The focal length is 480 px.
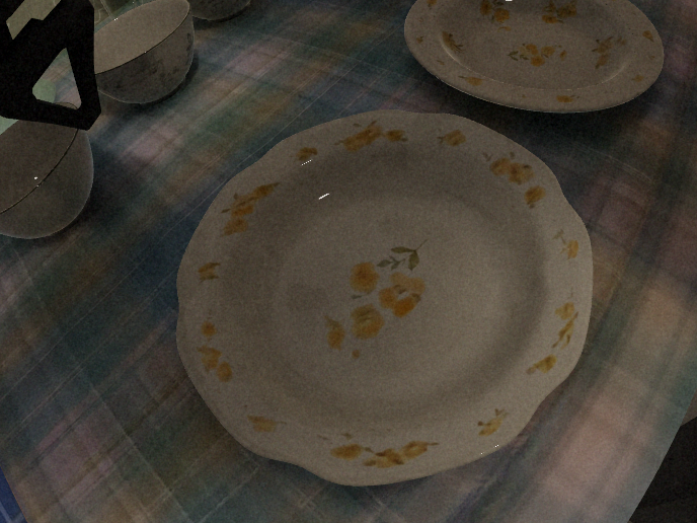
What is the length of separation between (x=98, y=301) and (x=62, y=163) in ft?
0.339

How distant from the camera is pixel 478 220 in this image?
0.892 ft

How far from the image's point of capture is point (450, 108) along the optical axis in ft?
1.114

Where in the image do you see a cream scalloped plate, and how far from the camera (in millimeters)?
(336, 274), 274 millimeters

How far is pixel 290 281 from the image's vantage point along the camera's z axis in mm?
277

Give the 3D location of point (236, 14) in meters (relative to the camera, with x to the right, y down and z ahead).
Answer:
(-0.123, -0.287, 0.490)

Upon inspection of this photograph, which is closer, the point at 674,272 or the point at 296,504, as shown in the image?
the point at 296,504

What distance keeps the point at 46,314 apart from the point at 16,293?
50 millimetres

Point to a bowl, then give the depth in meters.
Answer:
[22, 194], 0.357 meters

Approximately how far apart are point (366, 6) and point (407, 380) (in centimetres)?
38.6

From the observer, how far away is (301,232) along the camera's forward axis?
0.962ft

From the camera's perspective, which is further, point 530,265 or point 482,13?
point 482,13

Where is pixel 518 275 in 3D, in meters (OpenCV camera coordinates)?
(0.091, 0.008, 0.244)

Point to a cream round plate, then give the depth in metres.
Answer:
(587, 42), 0.345 metres

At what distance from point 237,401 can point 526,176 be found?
19.1 cm

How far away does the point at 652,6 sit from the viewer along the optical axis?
371 millimetres

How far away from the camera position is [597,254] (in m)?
0.255

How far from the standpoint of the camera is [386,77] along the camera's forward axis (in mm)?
374

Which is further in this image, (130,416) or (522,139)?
(522,139)

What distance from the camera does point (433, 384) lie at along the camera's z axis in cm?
22.8
